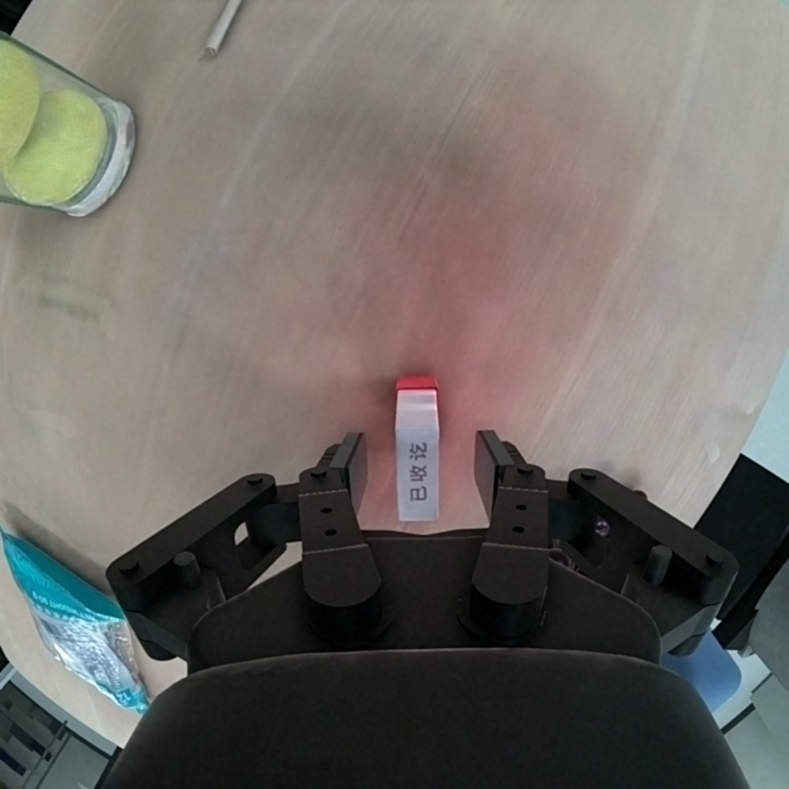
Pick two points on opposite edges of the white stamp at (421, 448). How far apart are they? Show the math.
True size ≈ 1.3 cm
Edge pixels: (395, 448), (438, 448)
Apparent size = 438 − 395 = 43 px
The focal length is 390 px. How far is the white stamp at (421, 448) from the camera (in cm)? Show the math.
Distance = focal length × true size / apparent size = 390 × 1.3 / 43 = 11.8 cm
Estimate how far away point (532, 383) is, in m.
0.18
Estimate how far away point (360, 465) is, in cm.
14.1
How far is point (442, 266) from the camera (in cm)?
16.5
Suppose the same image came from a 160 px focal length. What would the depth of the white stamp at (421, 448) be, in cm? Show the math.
Distance = focal length × true size / apparent size = 160 × 1.3 / 43 = 4.8 cm
